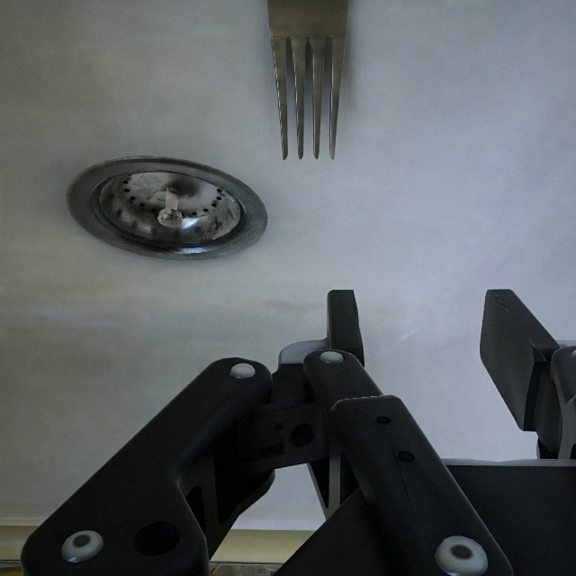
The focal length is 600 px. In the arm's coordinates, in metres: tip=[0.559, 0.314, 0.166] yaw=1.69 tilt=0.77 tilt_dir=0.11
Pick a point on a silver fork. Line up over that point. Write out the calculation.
Silver fork: pixel (296, 22)
Where the gripper would land: (392, 26)
Error right in the picture ~ -0.034 m
Error up in the picture ~ 0.005 m
Picture right, in the arm's axes = (cos(yaw), sin(yaw)) = (cos(1.69), sin(1.69)) = (-0.119, 0.993)
Picture up, in the arm's axes = (-sin(yaw), cos(yaw)) = (-0.993, -0.119)
Move = error right * picture right + error up * picture up = -0.034 * (-0.119, 0.993) + 0.005 * (-0.993, -0.119) = (-0.001, -0.034) m
Target = tip + move = (0.559, 0.314) + (-0.001, -0.034) = (0.558, 0.280) m
Distance to move = sqrt((-0.001)**2 + (-0.034)**2) = 0.034 m
Already lined up (within 0.02 m)? 0.034 >= 0.02, so no
